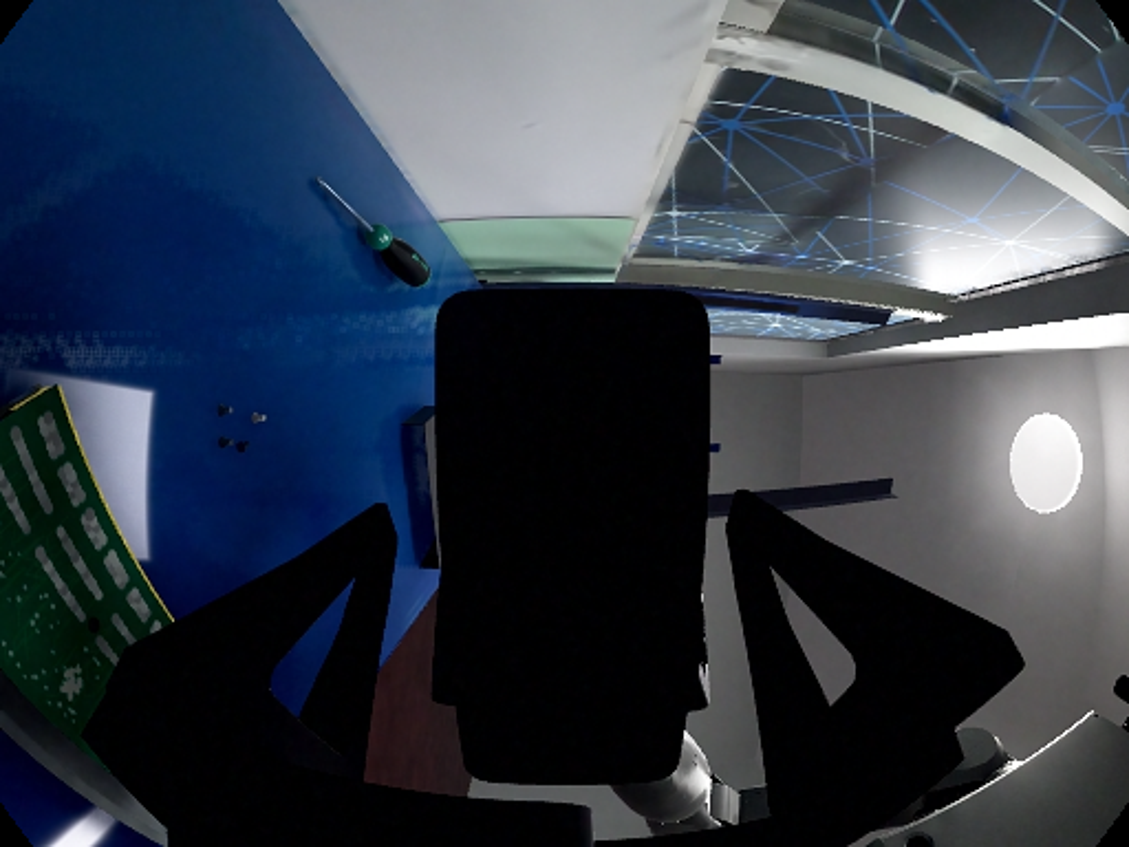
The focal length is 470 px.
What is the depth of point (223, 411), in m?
0.154
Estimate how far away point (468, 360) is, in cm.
12.5
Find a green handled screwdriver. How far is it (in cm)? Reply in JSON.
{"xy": [402, 259], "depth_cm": 31.6}
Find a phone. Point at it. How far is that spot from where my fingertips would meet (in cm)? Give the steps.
Where the fingertips would meet: at (560, 518), depth ≈ 11.5 cm
Phone: at (596, 376), depth ≈ 12.5 cm
Forward = object depth - fingertip depth = 12.5 - 11.5 = 1.0 cm
Right of the fingertips ≈ 1.0 cm
Down from the fingertips ≈ -3.6 cm
Straight-line distance = sqrt(forward^2 + right^2 + down^2) = sqrt(1.0^2 + 1.0^2 + (-3.6)^2) = 3.9 cm
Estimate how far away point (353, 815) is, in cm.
3.3
